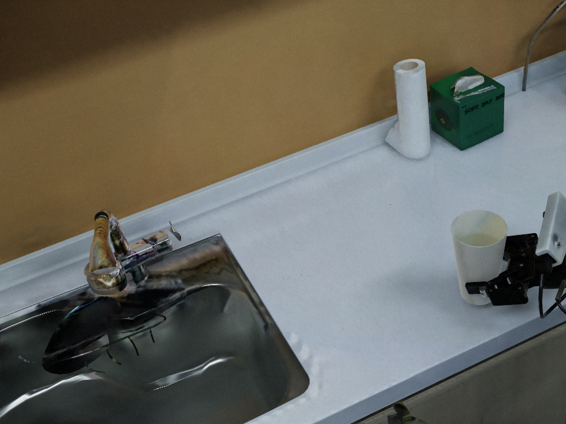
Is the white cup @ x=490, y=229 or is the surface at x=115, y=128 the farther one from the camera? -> The surface at x=115, y=128
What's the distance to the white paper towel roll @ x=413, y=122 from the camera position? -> Roughly 168 centimeters
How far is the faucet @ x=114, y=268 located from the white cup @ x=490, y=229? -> Roughly 61 centimeters
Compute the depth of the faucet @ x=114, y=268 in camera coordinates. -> Roughly 126 centimeters
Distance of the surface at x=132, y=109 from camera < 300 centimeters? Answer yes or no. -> Yes
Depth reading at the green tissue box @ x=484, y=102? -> Roughly 170 centimeters
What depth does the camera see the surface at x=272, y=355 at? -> Roughly 146 centimeters
